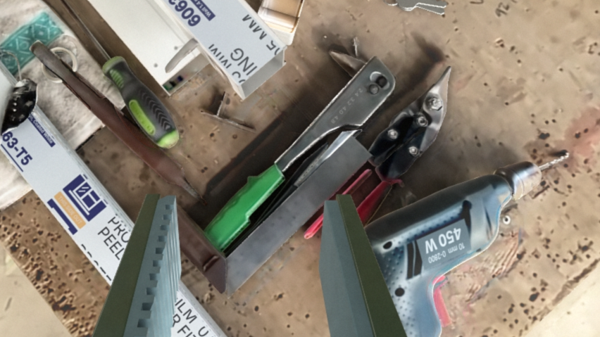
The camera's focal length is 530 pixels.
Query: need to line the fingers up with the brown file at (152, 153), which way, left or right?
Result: left
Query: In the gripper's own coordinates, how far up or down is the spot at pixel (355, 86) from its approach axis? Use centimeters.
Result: 12.0 down
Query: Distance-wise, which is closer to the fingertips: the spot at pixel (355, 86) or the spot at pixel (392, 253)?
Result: spot at pixel (392, 253)
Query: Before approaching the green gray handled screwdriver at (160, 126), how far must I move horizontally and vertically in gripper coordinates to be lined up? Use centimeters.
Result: 8.6 to the left, 15.2 down
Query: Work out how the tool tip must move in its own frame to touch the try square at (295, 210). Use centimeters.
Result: 4.9 to the right, 22.4 down, 32.7 forward
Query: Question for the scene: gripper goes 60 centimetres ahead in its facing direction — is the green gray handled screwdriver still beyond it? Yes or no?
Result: no
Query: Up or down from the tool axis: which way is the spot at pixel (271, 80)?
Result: down
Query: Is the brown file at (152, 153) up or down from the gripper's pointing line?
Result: down
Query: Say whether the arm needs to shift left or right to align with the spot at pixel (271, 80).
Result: right
